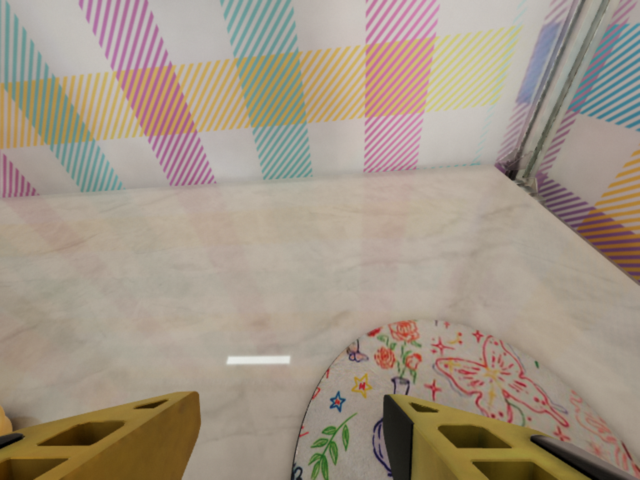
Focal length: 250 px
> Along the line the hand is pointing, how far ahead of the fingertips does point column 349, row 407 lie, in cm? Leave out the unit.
7.1
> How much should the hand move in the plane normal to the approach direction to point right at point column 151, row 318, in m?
0.140 to the left, 0.035 down
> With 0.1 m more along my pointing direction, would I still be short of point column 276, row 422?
nope
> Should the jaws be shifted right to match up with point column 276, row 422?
nope
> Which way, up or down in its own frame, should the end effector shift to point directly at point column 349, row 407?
down
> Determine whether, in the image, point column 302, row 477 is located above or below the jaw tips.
below
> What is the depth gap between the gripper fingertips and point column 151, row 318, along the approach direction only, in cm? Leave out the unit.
14.2
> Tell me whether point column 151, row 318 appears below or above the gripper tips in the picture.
above
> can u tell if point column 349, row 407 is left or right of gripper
right
